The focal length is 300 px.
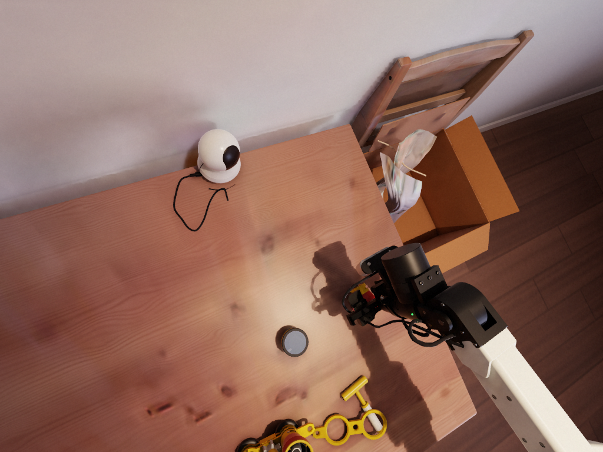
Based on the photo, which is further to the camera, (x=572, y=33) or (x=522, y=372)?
(x=572, y=33)

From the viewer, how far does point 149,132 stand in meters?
0.515

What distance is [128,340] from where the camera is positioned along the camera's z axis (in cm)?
53.5

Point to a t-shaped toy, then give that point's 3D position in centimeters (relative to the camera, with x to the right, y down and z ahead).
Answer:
(353, 388), at (10.3, 32.5, 59.9)

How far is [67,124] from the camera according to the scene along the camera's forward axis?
1.377ft

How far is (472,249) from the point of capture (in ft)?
2.922

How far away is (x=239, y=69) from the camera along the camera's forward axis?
1.486 feet

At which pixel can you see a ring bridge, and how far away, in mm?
(360, 431), 583 mm

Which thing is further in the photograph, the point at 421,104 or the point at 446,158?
the point at 446,158

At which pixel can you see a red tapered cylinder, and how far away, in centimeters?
(287, 438), 50.9 centimeters

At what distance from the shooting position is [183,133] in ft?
1.831

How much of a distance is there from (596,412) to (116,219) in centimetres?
245.8

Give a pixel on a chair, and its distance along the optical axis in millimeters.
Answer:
(424, 79), 737 millimeters

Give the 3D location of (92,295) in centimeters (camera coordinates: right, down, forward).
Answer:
(-37.5, 12.4, 53.5)

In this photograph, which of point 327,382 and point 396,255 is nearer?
point 396,255

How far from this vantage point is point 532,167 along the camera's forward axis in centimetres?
188.5

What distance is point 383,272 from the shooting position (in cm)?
48.0

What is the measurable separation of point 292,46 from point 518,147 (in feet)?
6.605

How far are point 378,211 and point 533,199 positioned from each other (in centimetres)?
167.6

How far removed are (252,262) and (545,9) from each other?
33.57 inches

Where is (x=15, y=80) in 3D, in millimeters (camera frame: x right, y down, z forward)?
(-313, -159, 327)
